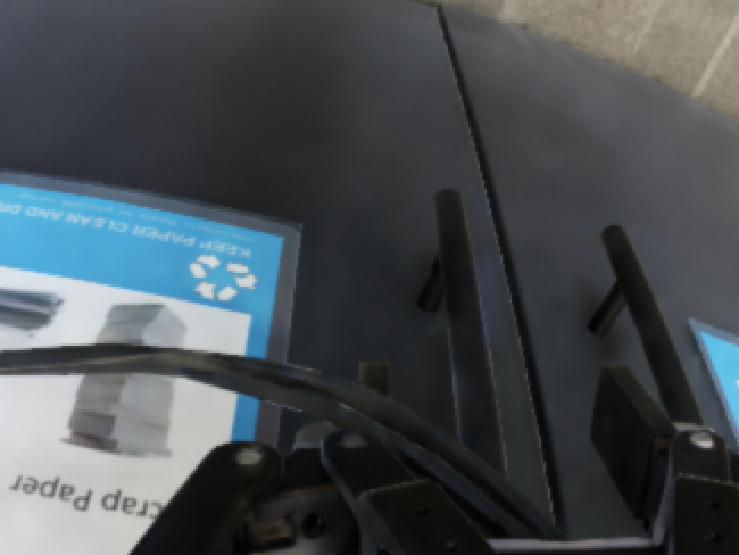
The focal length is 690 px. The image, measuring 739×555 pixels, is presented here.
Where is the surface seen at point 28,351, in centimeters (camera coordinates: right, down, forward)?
(-6.8, 1.3, 12.7)

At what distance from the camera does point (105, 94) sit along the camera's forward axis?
0.328 meters

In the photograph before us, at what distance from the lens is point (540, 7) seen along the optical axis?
2.097 feet

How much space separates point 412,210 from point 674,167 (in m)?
0.264

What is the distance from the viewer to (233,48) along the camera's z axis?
15.97 inches

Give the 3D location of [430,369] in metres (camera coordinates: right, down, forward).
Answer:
(0.021, 0.032, 0.239)

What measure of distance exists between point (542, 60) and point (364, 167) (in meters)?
0.309

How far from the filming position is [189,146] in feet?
1.008

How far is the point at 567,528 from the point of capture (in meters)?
0.202

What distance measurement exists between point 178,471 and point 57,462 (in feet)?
0.109

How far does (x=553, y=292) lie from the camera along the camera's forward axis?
298 mm

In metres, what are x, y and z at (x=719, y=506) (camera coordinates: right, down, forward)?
(0.055, 0.033, 0.094)

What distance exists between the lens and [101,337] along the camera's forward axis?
203mm

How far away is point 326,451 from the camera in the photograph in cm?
11.9

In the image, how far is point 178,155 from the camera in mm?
299

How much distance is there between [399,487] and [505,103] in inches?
15.56
